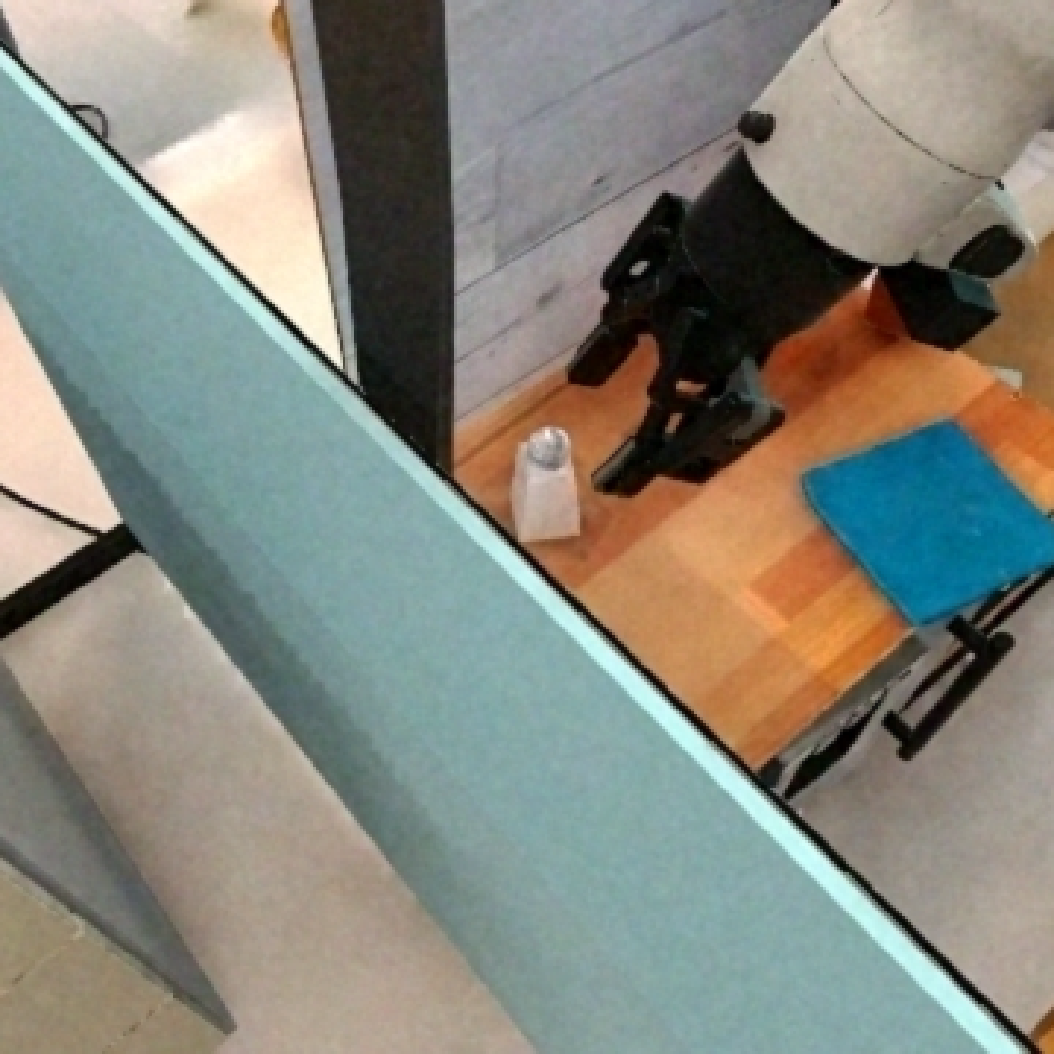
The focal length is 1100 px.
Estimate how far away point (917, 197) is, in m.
0.396
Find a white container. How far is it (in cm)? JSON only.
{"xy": [537, 484], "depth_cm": 58.6}
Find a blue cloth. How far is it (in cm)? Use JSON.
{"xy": [938, 513], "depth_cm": 61.0}
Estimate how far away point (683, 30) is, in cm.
53.8
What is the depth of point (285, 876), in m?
1.068
